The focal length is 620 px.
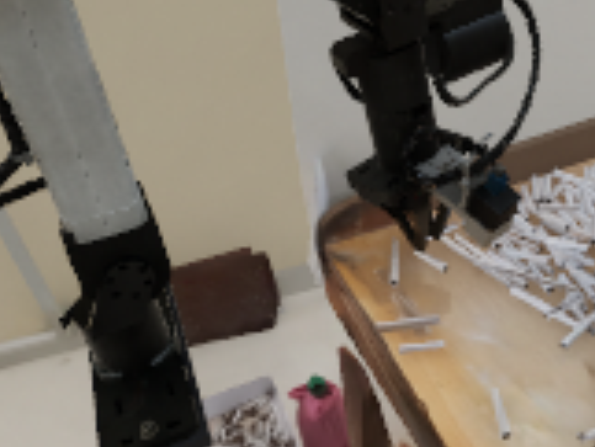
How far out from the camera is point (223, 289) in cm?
169.0

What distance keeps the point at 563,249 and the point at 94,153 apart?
419mm

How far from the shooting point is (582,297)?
0.517m

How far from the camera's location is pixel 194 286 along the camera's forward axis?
167.7 centimetres

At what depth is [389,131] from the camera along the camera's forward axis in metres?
0.498

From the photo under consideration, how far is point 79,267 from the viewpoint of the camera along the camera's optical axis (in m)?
0.451

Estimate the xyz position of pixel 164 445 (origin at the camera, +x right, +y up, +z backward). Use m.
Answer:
(-0.095, -0.167, -0.476)

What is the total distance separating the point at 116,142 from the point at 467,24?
0.908 ft

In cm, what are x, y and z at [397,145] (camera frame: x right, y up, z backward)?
(8.6, 6.2, -50.4)

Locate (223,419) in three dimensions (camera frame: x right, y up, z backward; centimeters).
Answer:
(-13.5, -39.4, -125.4)

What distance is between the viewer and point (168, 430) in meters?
0.478

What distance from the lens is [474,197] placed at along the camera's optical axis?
18.23 inches

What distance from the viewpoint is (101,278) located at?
45.9 centimetres

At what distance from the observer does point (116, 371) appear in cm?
52.0

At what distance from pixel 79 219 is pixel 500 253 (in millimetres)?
382
